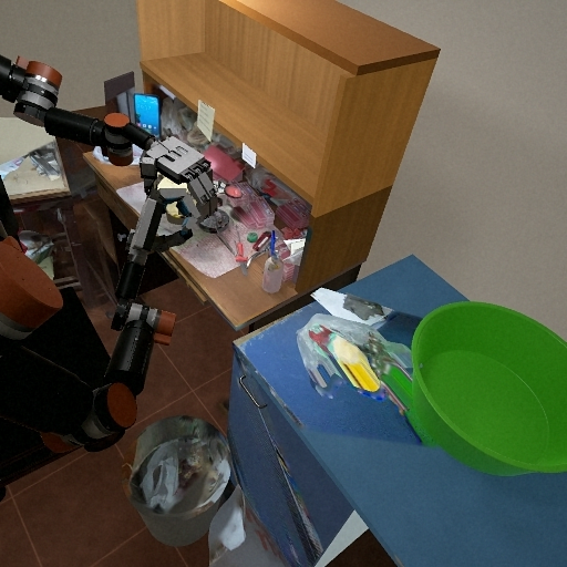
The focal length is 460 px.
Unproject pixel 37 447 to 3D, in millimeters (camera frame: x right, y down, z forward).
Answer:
(-667, 445, 1238)

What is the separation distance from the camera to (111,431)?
817mm

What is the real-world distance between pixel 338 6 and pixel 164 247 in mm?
696

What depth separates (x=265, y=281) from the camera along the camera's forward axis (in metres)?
1.169

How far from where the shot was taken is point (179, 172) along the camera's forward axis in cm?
113.5

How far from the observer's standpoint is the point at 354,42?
0.888 m

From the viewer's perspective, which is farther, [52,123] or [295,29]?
[52,123]

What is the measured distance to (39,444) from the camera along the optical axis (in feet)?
4.024

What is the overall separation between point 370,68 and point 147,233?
565 mm

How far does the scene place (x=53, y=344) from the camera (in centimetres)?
143.0

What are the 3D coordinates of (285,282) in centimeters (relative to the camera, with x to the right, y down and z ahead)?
(0.4, -0.1, 122.2)

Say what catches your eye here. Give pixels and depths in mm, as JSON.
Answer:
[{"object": "plastic liquid bottle", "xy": [271, 278], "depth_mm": 1148}]

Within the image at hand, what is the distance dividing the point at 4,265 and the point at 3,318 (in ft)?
0.225

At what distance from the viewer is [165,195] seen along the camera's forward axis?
1032mm

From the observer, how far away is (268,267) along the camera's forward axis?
3.710ft

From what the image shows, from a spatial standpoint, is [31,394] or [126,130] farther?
[126,130]

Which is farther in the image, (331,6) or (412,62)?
(331,6)

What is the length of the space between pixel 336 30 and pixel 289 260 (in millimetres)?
525
